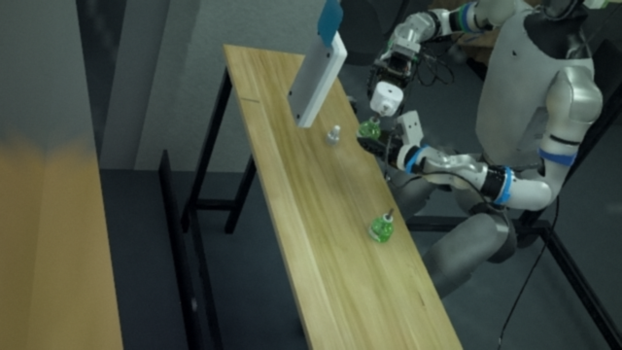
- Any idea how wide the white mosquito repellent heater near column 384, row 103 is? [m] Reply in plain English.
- The true width of the white mosquito repellent heater near column 384, row 103 is 0.05 meters.
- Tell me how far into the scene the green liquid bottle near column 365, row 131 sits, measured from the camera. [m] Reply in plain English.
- The depth at the green liquid bottle near column 365, row 131 is 1.38 meters.
